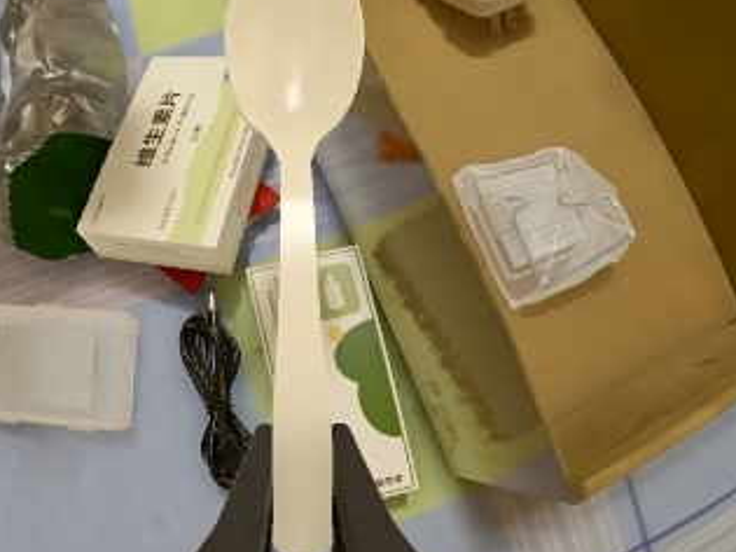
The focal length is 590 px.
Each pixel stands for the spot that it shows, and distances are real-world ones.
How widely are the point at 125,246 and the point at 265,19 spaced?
0.471 feet

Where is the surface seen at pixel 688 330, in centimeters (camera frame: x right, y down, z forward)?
(18.8, 3.0, 31.2)

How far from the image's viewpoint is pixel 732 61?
0.858 ft

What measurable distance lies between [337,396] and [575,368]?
130mm

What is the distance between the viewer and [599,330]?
0.304 metres

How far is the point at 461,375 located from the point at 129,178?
6.67 inches

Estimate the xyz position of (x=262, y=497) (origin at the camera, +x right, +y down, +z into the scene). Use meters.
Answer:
(-0.018, 0.038, 0.097)

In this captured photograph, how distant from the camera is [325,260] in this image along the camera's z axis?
0.270 meters

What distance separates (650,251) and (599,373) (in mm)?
80

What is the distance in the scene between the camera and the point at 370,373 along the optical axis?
26.1 centimetres

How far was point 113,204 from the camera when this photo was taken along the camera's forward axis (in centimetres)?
24.9

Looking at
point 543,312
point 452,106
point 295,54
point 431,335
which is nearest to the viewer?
point 295,54

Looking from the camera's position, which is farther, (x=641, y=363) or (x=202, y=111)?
(x=641, y=363)

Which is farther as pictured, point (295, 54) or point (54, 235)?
point (54, 235)

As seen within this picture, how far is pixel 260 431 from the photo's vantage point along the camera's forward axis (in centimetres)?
11.7

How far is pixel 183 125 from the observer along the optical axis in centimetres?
26.6

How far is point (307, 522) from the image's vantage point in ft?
0.390
